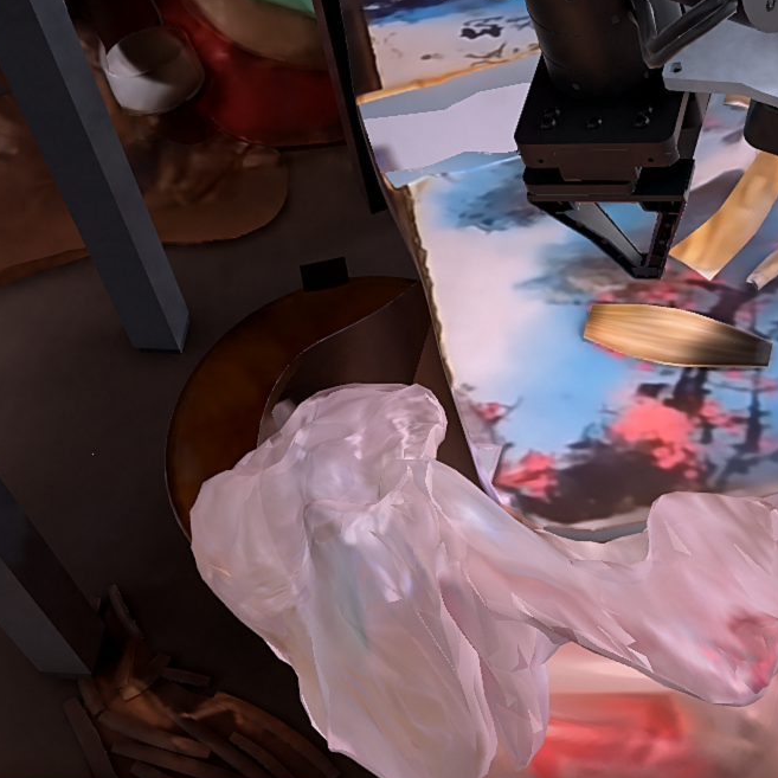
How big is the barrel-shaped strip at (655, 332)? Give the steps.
True size ≈ 9.2 cm
Edges: (587, 319), (769, 356)
Size in pixels = sqrt((769 - 587)^2 + (356 - 319)^2) = 186 px
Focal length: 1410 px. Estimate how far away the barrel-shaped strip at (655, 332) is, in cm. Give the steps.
Depth = focal length * true size / size in pixels = 1410 * 9.2 / 186 = 69.7 cm
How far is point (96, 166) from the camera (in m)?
1.068
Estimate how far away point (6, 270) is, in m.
1.308
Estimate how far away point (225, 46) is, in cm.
136.9
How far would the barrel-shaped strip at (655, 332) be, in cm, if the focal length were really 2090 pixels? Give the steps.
Depth = focal length * true size / size in pixels = 2090 * 9.2 / 186 = 103.4 cm
